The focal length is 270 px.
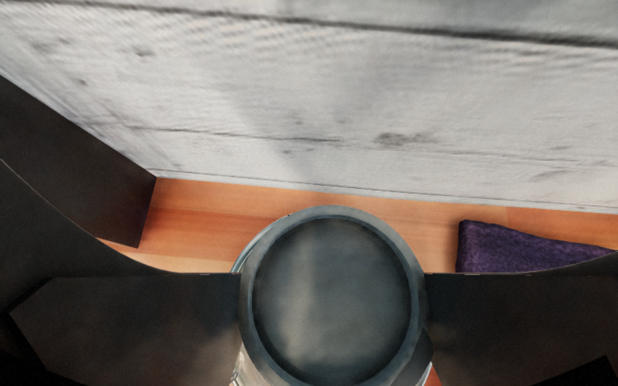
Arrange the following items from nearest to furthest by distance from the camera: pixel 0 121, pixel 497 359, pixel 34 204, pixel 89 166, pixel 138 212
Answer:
pixel 34 204, pixel 497 359, pixel 0 121, pixel 89 166, pixel 138 212

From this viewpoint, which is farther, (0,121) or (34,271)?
(0,121)

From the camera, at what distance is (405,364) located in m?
0.087

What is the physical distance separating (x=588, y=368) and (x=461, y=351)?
0.253ft

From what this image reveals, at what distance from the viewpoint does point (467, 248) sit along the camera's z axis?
5.98 inches

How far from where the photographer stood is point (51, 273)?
2.9 centimetres

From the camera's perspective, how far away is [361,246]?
105mm

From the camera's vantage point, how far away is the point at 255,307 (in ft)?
0.324

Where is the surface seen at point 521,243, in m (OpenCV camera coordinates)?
(0.119, 0.028, 0.154)

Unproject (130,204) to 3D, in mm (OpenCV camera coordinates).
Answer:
(-98, 6, 150)

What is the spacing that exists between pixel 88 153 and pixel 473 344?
0.516ft

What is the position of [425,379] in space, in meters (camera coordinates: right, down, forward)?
(0.050, 0.080, 0.117)

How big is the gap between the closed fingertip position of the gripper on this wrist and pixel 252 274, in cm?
3.5

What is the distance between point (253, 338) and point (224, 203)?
0.316 feet

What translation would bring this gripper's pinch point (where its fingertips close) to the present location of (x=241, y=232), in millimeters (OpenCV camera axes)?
(-47, -14, 49)

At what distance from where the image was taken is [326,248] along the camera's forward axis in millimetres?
105

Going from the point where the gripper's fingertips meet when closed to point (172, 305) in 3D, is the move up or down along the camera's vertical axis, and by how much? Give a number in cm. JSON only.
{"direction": "up", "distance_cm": 1.7}

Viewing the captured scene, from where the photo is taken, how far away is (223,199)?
16.9cm

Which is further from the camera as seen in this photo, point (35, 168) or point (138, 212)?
point (138, 212)

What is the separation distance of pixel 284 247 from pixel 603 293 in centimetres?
8.4

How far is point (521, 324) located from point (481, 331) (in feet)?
0.045

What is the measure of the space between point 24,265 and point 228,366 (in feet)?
0.238

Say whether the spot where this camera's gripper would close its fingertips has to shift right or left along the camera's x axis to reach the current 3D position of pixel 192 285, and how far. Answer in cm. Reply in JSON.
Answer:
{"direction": "left", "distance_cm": 3.2}

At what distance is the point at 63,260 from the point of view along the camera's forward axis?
0.030 meters

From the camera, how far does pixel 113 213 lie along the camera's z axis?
13.8 cm

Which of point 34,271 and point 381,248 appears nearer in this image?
point 34,271

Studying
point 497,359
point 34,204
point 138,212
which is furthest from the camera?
point 138,212
